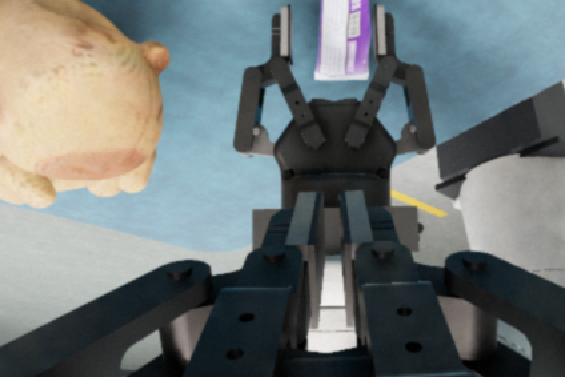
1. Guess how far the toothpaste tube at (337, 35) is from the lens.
around 0.419 metres
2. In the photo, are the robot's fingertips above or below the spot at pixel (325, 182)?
below
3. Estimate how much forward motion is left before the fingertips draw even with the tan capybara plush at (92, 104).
around 0.186 metres
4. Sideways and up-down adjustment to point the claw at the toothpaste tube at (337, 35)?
right by 0.003 metres and up by 0.031 metres
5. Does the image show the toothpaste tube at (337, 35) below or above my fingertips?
above
